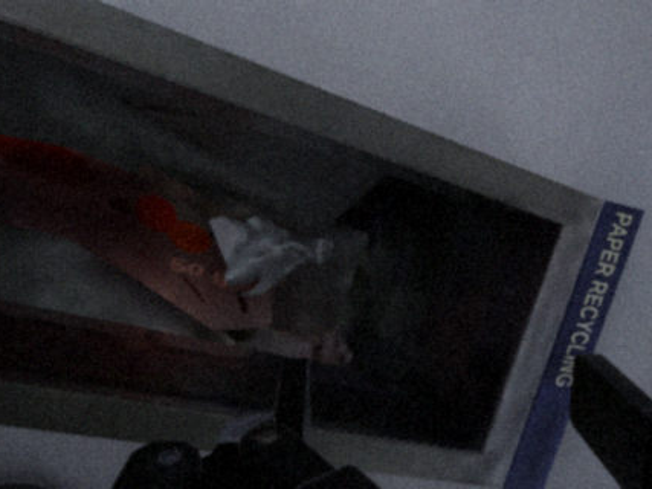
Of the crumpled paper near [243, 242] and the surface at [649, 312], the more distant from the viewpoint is the crumpled paper near [243, 242].
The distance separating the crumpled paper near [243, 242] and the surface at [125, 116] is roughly 18 cm.
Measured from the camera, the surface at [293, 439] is 11 cm away.
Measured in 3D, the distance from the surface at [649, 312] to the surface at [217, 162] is 34 cm.
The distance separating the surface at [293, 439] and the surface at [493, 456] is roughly 23 cm.
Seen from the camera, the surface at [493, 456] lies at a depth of 30 cm.
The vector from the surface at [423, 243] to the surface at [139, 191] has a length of 29 cm.
